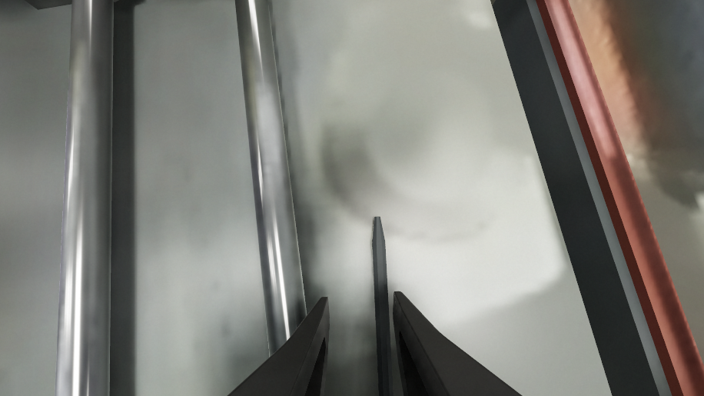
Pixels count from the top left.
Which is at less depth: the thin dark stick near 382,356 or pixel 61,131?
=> The thin dark stick near 382,356, by the look of it.
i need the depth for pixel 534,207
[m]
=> It's about 0.129 m away.
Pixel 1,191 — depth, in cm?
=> About 14.3 cm from the camera.
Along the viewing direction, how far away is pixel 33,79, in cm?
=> About 15.4 cm from the camera.
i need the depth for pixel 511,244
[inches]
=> The camera is 5.0 in from pixel 511,244.
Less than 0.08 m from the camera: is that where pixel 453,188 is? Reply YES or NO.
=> NO
